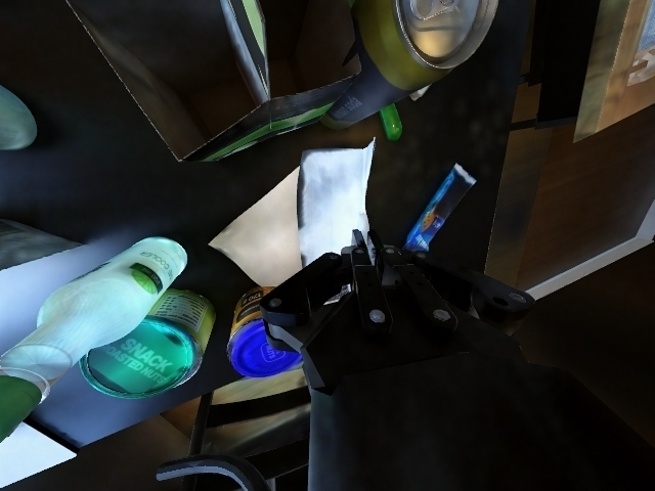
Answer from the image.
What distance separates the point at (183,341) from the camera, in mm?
about 182 mm
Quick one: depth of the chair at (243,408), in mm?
about 575 mm
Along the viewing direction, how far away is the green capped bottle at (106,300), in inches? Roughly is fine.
about 5 in
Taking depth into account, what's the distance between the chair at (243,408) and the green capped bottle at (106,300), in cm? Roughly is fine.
about 66 cm
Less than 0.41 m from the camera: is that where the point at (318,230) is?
yes
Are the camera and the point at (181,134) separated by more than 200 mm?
no
